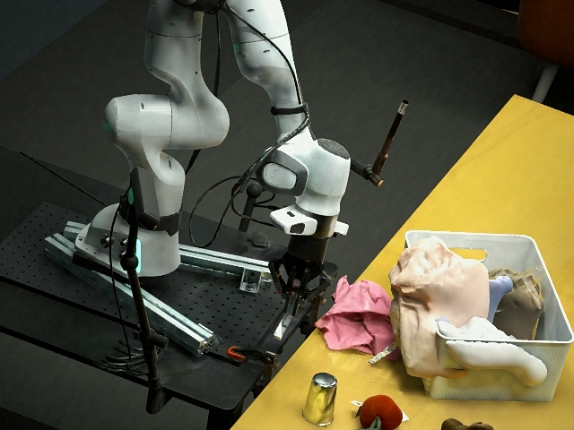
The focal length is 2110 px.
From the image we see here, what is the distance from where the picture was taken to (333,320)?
4416mm

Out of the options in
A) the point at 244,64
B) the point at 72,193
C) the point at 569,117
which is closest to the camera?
the point at 244,64

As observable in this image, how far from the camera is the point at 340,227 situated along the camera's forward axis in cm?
420.0

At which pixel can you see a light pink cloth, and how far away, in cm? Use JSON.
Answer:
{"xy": [460, 285], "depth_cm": 423.6}

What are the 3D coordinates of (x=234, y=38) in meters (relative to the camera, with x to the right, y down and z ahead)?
(-0.101, -0.341, 4.065)

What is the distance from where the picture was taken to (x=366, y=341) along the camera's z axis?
4.390 m

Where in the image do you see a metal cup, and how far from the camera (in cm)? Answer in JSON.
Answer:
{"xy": [322, 407], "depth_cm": 414.7}

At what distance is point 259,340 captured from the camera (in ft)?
14.276

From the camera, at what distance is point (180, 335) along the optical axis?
14.057 ft

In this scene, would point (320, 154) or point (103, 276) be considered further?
point (103, 276)

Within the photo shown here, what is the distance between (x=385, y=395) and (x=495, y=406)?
27.6cm

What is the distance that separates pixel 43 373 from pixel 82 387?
11.1cm

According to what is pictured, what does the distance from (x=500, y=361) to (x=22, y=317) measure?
0.974 metres

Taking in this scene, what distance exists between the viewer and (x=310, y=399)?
415.1 cm

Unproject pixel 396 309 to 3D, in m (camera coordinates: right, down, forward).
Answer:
(0.223, 0.192, 4.283)

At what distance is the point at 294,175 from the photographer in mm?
4076

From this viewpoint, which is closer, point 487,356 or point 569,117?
point 487,356

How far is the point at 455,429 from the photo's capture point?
4.160 m

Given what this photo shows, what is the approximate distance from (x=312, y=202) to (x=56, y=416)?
1.399 meters

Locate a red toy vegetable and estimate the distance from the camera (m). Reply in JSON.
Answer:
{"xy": [371, 415], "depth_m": 4.144}
